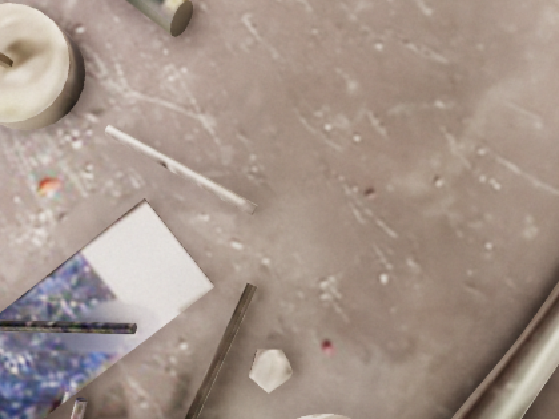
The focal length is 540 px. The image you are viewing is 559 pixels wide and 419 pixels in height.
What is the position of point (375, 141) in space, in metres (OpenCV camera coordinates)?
(0.020, -0.014, 0.111)

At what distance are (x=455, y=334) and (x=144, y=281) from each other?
0.065 metres

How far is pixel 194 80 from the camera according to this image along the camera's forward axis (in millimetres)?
116

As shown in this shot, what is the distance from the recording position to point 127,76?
11.7 centimetres

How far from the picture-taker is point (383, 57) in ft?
0.366

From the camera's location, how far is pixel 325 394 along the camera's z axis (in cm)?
11.0

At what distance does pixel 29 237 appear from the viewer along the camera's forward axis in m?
0.118

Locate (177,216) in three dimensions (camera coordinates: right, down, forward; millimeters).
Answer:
(-21, 2, 115)

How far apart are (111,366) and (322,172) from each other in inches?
2.35

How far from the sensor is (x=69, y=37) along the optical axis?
4.56 inches

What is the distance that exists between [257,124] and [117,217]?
0.035m

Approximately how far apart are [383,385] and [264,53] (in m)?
0.073

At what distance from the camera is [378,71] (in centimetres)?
11.2

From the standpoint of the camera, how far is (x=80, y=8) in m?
0.119
